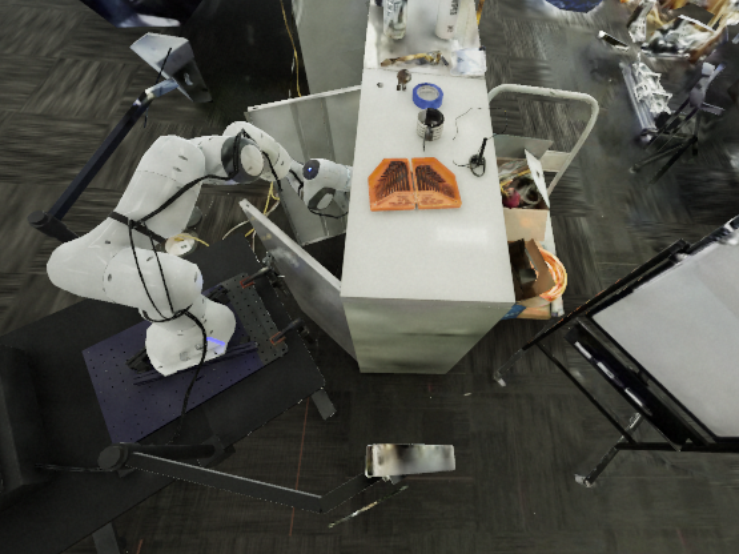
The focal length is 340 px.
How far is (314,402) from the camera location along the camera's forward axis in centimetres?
169.3

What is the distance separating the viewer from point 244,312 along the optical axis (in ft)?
3.540

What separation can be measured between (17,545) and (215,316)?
0.630 m

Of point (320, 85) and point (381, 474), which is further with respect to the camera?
point (320, 85)

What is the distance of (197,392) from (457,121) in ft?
3.773

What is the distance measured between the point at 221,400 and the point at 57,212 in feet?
1.892

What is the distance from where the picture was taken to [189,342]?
913 millimetres

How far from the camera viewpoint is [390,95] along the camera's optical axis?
120.1 cm

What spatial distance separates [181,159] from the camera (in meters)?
0.737

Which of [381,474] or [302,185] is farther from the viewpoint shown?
[302,185]

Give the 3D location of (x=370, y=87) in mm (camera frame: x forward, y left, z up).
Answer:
(1220, -19, 676)

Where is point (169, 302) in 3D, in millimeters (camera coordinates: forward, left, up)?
(658, 344, -46)

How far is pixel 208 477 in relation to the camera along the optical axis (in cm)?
57.7

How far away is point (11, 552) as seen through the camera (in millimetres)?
867

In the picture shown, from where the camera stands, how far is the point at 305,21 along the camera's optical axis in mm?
2016

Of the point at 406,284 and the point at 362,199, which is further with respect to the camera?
the point at 362,199

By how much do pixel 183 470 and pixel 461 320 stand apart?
725 millimetres
